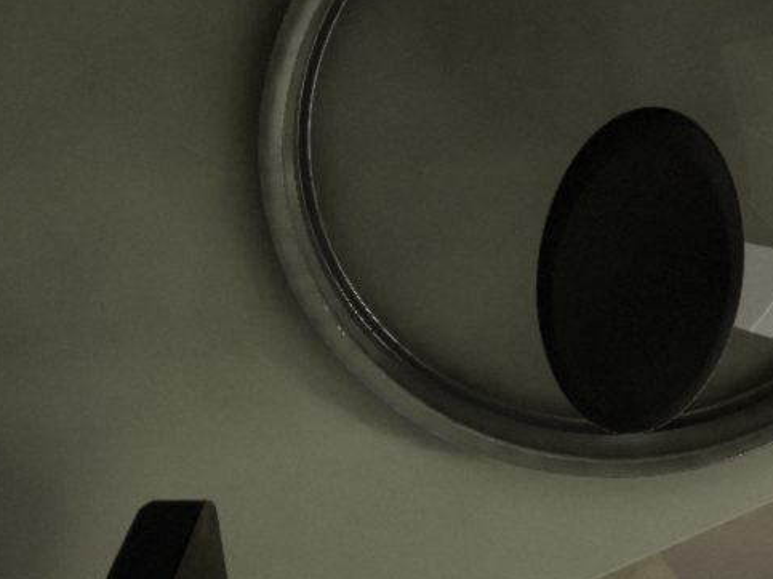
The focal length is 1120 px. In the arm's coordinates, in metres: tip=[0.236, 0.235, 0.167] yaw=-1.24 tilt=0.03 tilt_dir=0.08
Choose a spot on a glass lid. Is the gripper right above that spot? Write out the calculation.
Glass lid: pixel (698, 211)
Going straight down, the gripper lands at: (540, 174)
Gap right in the picture ≈ 0.026 m
Gap up in the picture ≈ 0.005 m (measured in the arm's xy plane; from this camera angle, the point appears below the landing spot)
Picture right, in the arm's axes = (cos(yaw), sin(yaw)) = (cos(-1.24), sin(-1.24)) = (0.325, -0.946)
Picture up, in the arm's axes = (-sin(yaw), cos(yaw)) = (0.946, 0.325)
Move = gap right × picture right + gap up × picture up = 0.026 × (0.325, -0.946) + 0.005 × (0.946, 0.325) = (0.013, -0.023) m
Goal = tip + move = (0.236, 0.235) + (0.013, -0.023) = (0.249, 0.212) m
Distance to move = √(0.013² + (-0.023)²) = 0.026 m
Lined up (within 0.02 m)? 0.026 ≥ 0.02, so no
